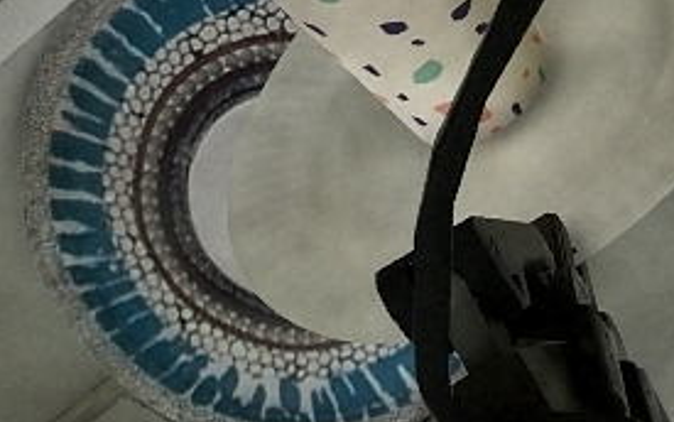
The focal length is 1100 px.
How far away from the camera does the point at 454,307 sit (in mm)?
233

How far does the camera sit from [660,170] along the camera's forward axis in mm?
324

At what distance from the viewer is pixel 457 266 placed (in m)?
0.232

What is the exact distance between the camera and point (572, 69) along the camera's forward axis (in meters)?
0.394

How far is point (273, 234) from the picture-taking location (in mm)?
424

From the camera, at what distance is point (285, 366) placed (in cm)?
94.3

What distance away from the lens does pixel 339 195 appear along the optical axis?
429mm

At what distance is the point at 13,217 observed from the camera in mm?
988

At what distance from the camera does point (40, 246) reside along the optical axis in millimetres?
936
